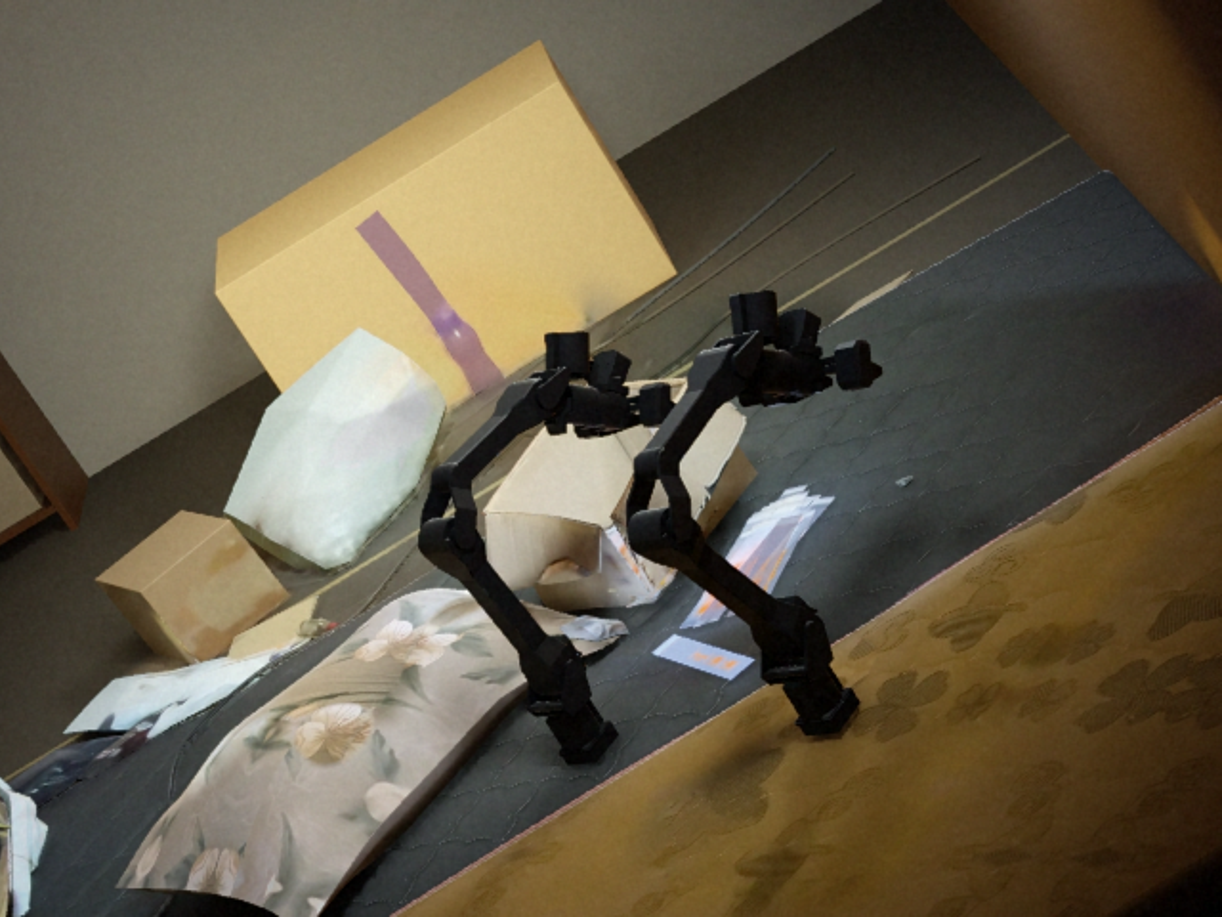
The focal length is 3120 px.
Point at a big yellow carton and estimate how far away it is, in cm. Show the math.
Pixel: (531, 197)
Endpoints: (265, 367), (610, 155)
Size in pixels = sqrt((610 - 265)**2 + (367 - 155)**2) = 405 px
True size ~ 80.2 cm
Depth = focal length * true size / size in pixels = 3120 * 80.2 / 405 = 617.8 cm
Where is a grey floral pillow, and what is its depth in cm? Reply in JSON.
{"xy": [388, 686], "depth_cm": 464.7}
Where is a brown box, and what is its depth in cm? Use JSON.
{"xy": [199, 598], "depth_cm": 576.9}
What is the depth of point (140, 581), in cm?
576.8
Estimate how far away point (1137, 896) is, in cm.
334.4
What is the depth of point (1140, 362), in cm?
451.1
